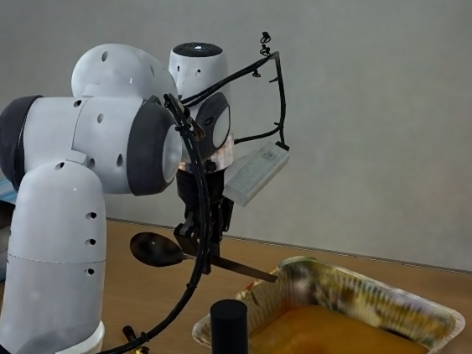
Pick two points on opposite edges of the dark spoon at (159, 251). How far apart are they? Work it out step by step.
Real size ≈ 8.4 cm
Edge pixels: (130, 241), (184, 260)
Size in the image = √((184 - 130)² + (260 - 241)²) = 57 px
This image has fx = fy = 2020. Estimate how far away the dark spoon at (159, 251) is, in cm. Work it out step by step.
Depth = focal length · real size / size in the image = 2020 · 8.4 / 57 = 297.7 cm
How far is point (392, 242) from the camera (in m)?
3.16
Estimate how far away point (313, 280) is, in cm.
303.3
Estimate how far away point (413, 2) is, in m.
2.95
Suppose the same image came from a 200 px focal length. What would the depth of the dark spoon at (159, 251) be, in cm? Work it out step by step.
Depth = focal length · real size / size in the image = 200 · 8.4 / 57 = 29.5 cm
